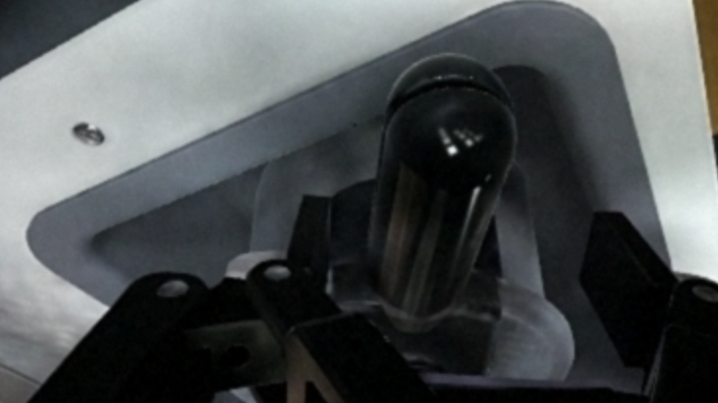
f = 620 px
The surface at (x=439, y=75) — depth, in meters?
around 0.128 m
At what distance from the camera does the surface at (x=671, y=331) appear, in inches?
around 3.8 in
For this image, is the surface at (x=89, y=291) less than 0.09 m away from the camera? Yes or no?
no
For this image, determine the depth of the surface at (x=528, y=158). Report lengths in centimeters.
around 26.9 cm
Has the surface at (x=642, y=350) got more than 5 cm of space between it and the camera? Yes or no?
yes
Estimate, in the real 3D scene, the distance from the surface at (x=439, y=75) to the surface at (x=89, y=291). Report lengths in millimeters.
around 156 mm
